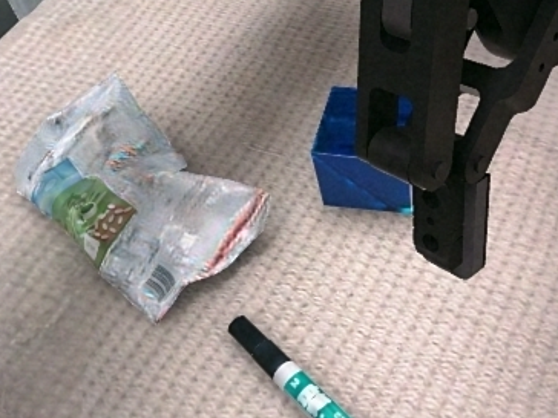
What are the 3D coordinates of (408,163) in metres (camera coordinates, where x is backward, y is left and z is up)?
(-0.190, -0.033, 0.012)

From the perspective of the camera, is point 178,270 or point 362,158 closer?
point 362,158

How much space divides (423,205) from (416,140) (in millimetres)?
40

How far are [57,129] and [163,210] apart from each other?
0.378ft

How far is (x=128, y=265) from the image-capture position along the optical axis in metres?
0.496

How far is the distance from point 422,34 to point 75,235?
1.283 feet

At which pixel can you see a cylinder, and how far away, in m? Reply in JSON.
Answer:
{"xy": [261, 348], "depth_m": 0.440}

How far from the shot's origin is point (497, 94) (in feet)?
0.644

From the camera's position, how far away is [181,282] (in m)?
0.477

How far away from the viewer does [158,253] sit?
493mm

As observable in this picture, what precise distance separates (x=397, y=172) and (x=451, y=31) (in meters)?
0.039

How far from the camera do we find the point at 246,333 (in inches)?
17.68

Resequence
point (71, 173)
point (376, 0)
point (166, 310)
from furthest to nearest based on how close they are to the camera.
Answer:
point (71, 173) > point (166, 310) > point (376, 0)

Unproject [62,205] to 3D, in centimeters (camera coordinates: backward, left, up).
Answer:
(-52.8, 14.8, 0.2)

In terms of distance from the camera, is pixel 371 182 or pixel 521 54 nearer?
pixel 521 54

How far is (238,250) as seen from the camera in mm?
488

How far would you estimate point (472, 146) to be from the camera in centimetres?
19.8

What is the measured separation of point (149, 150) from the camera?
54.5 cm
